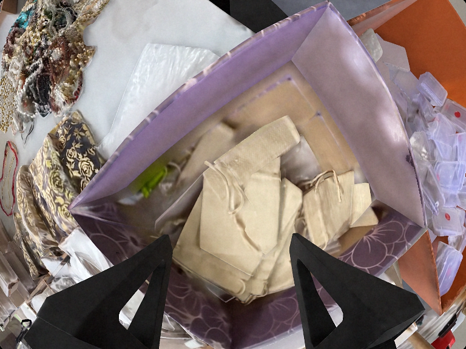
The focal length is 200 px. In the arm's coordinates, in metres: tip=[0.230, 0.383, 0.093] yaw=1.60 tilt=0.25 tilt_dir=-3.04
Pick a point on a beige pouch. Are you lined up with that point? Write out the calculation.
Beige pouch: pixel (260, 228)
Going straight down, the gripper lands at: (232, 203)
Offset right in the image ≈ 0.026 m
Offset up in the image ≈ -0.025 m
Image right, in the arm's axes = (cos(yaw), sin(yaw)) = (cos(1.60), sin(1.60)) = (-0.029, 1.000)
Image up, in the arm's axes = (-sin(yaw), cos(yaw)) = (-1.000, -0.029)
Move = offset right × image right + offset up × image up = 0.026 × (-0.029, 1.000) + (-0.025) × (-1.000, -0.029) = (0.024, 0.027) m
Goal = tip + move = (0.230, 0.383) + (0.024, 0.027) = (0.254, 0.410) m
Distance to move = √(0.024² + 0.027²) = 0.036 m
Lined up (within 0.02 m)? 0.036 ≥ 0.02, so no
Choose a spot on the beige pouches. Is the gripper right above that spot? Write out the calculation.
Beige pouches: pixel (216, 279)
Going straight down, the gripper lands at: (232, 203)
Offset right in the image ≈ -0.018 m
Offset up in the image ≈ -0.086 m
Image right, in the arm's axes = (cos(yaw), sin(yaw)) = (cos(1.60), sin(1.60)) = (-0.029, 1.000)
Image up, in the arm's axes = (-sin(yaw), cos(yaw)) = (-1.000, -0.029)
Move = offset right × image right + offset up × image up = -0.018 × (-0.029, 1.000) + (-0.086) × (-1.000, -0.029) = (0.087, -0.016) m
Goal = tip + move = (0.230, 0.383) + (0.087, -0.016) = (0.317, 0.367) m
Distance to move = √(0.087² + (-0.016)²) = 0.088 m
Lined up (within 0.02 m)? 0.088 ≥ 0.02, so no
